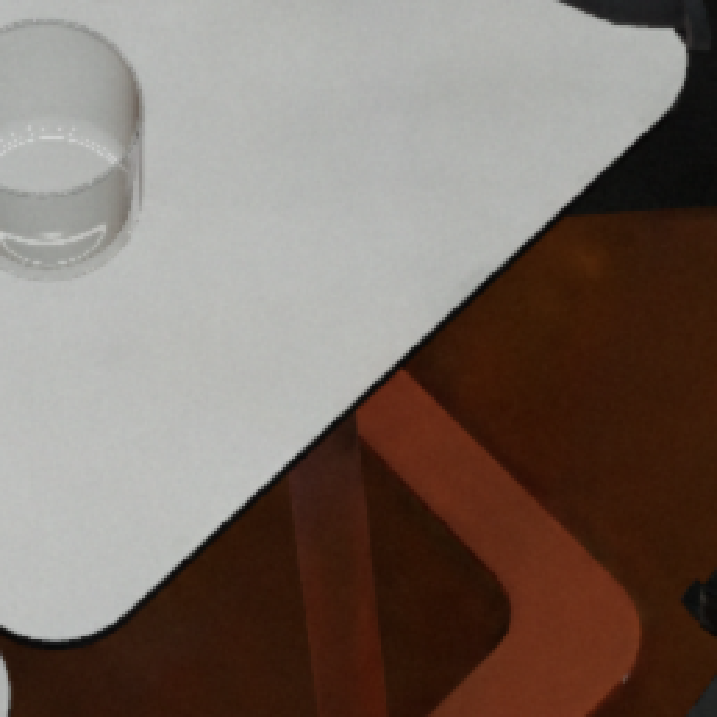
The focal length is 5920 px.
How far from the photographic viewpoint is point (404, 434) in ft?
10.251

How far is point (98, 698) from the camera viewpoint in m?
3.071

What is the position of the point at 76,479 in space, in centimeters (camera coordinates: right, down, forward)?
(-11.6, 5.0, 243.9)

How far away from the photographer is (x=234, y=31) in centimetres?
252.5

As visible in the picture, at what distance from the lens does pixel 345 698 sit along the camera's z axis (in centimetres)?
281.9

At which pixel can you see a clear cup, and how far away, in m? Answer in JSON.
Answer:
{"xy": [54, 157], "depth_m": 2.495}

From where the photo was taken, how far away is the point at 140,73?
2.516 m

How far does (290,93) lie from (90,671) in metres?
0.637

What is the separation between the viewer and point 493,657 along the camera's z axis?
307.3cm

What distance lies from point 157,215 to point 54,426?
0.106 metres

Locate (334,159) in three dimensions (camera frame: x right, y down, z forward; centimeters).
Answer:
(-1.0, -8.4, 250.1)

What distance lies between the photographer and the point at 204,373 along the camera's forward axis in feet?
8.068

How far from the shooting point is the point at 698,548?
10.202 ft
